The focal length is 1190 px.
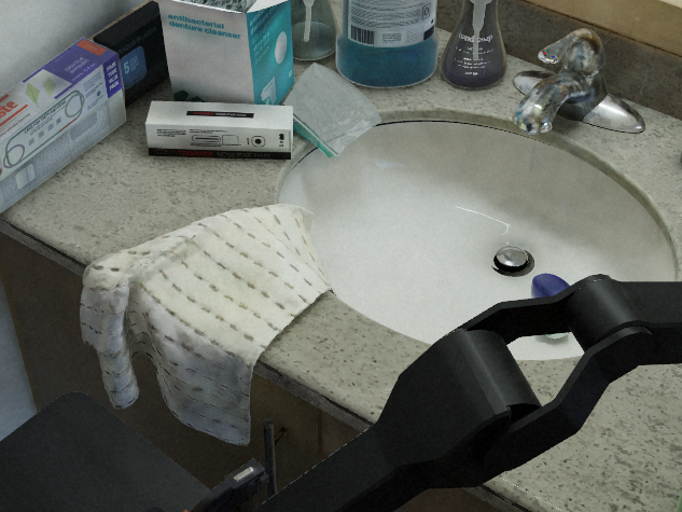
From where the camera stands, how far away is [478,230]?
4.609ft

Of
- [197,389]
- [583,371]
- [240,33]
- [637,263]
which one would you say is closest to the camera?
[583,371]

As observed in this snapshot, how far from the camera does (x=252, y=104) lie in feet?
4.198

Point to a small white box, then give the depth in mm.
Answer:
(212, 139), 1259 mm

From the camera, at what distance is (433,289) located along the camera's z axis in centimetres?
132.2

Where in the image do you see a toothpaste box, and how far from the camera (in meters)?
(45, 136), 1.198 meters

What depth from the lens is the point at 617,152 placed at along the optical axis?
4.237 feet

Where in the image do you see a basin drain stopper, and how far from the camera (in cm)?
[516, 257], 137.3 cm

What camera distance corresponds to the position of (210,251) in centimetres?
113.3

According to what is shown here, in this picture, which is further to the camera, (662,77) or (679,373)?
(662,77)

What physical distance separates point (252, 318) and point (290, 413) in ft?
0.381

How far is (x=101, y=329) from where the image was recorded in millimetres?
1145

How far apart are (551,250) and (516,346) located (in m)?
0.171

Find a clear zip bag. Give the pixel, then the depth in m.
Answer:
(317,112), 1.325 m

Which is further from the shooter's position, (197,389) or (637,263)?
(637,263)

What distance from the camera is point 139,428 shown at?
1.366m

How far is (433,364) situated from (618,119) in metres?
0.698

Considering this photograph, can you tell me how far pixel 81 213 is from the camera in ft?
3.970

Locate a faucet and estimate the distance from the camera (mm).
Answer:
[589,53], 1273 mm

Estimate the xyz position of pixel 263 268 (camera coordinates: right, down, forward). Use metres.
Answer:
(-0.073, 0.012, 1.120)

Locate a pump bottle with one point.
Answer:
[479,68]

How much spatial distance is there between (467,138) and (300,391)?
44.9 centimetres

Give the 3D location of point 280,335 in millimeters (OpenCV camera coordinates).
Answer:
(-56, 74, 1093)
